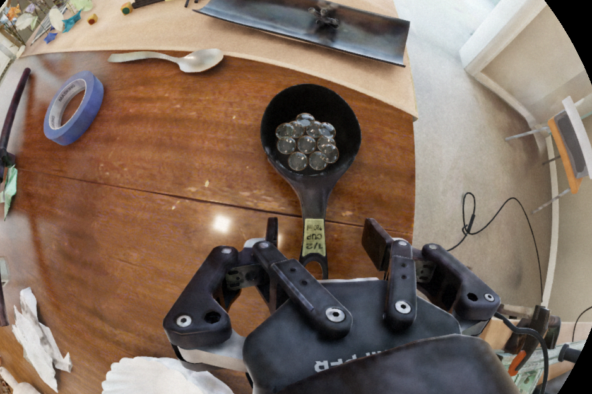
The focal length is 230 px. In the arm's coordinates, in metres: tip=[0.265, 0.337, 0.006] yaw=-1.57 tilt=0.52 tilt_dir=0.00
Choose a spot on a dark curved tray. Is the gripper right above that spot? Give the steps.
Dark curved tray: pixel (289, 10)
Spot straight below the gripper: (320, 226)
Offset right in the image ≈ -0.019 m
Offset up in the image ≈ 0.275 m
Image right, in the arm's axes = (cos(yaw), sin(yaw)) = (cos(-1.57), sin(-1.57)) = (0.001, -1.000)
Image up, in the arm's axes = (-sin(yaw), cos(yaw)) = (1.000, 0.001)
Move = offset right × image right + offset up × image up = -0.019 × (0.001, -1.000) + 0.275 × (1.000, 0.001) = (0.275, 0.019) m
Target = tip + move = (0.265, 0.337) + (0.275, 0.019) = (0.540, 0.356) m
Distance to move = √(0.275² + 0.019²) = 0.276 m
Lined up (within 0.02 m)? 0.276 ≥ 0.02, so no
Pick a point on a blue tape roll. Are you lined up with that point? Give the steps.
Blue tape roll: pixel (93, 105)
Spot straight below the gripper: (320, 226)
Offset right in the image ≈ -0.266 m
Offset up in the image ≈ 0.144 m
Image right, in the arm's axes = (cos(yaw), sin(yaw)) = (cos(-1.57), sin(-1.57)) = (0.001, -1.000)
Image up, in the arm's axes = (-sin(yaw), cos(yaw)) = (1.000, 0.001)
Move = offset right × image right + offset up × image up = -0.266 × (0.001, -1.000) + 0.144 × (1.000, 0.001) = (0.144, 0.266) m
Target = tip + move = (0.265, 0.337) + (0.144, 0.266) = (0.409, 0.603) m
Distance to move = √(0.144² + 0.266²) = 0.302 m
Lined up (within 0.02 m)? 0.302 ≥ 0.02, so no
